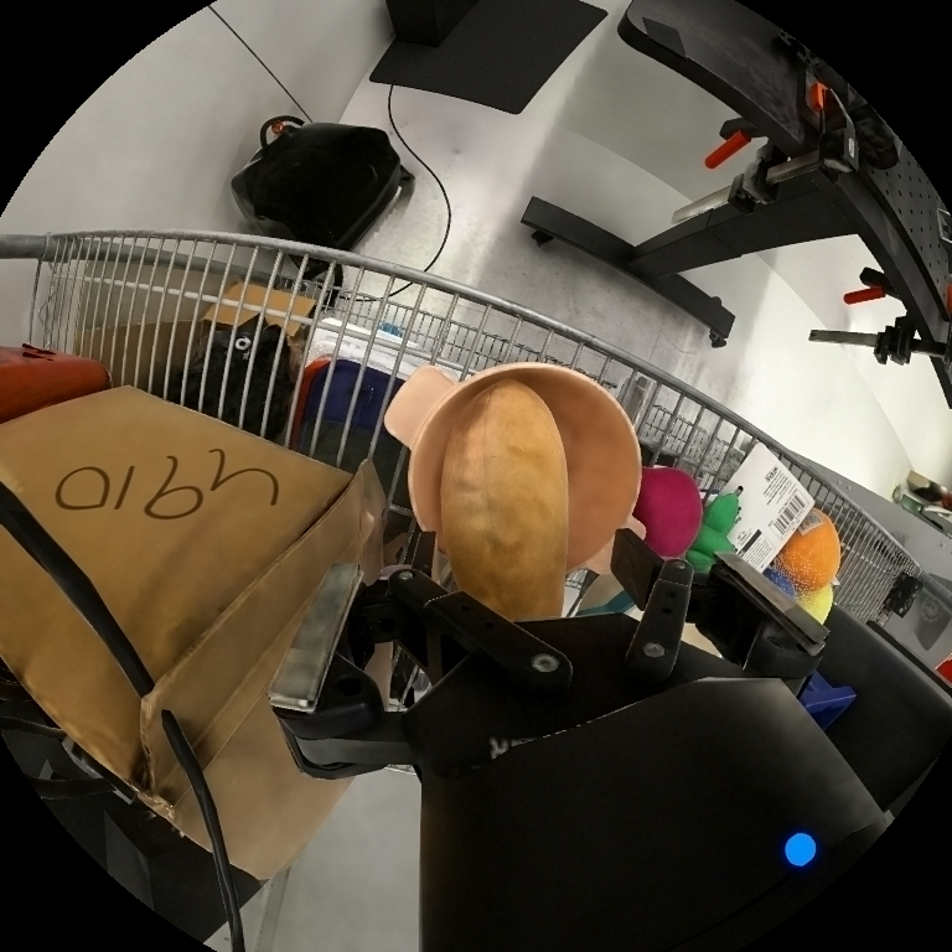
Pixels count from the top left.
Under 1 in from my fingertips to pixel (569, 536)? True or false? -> false
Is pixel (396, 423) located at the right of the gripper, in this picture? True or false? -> false
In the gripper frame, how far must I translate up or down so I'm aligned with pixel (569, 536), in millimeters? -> 18 mm down
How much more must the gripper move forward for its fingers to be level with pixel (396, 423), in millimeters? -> around 17 mm
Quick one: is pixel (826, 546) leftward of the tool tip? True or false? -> false
